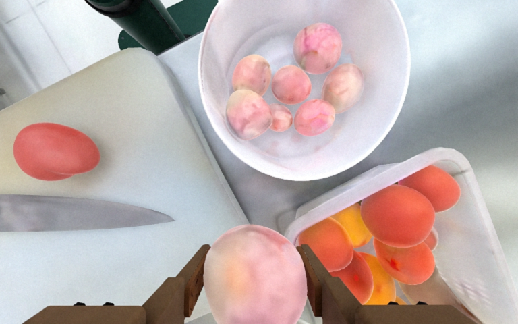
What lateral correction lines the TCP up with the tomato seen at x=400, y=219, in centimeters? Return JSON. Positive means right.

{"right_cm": 12.3}

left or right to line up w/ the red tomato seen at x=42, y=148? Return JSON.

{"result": "left"}

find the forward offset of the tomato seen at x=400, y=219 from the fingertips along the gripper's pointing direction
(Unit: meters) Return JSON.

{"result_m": 0.040}

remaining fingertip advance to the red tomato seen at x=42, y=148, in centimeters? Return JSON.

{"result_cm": 4.6}

